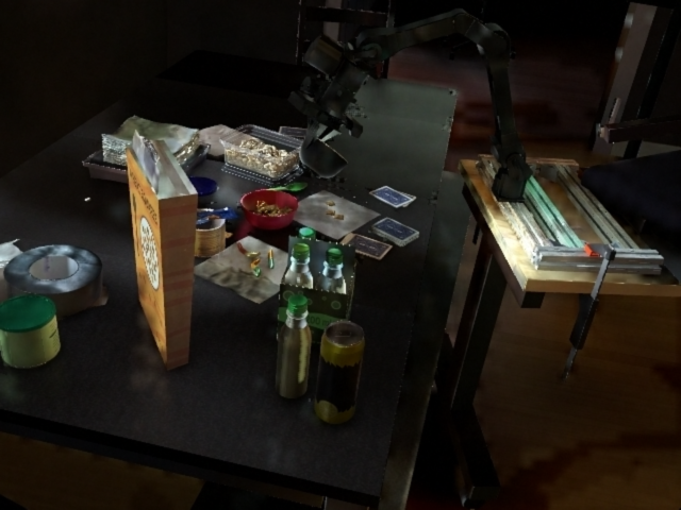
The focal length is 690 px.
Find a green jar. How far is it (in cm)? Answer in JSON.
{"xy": [27, 338], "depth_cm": 100.0}
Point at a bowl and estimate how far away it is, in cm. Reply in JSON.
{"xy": [313, 159], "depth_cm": 147.7}
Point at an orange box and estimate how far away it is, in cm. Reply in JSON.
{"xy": [175, 205], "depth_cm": 91.8}
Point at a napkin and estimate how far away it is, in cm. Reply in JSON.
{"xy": [231, 260], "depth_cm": 132.5}
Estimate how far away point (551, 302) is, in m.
2.652
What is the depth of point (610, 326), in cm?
255.0
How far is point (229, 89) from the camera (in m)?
2.163
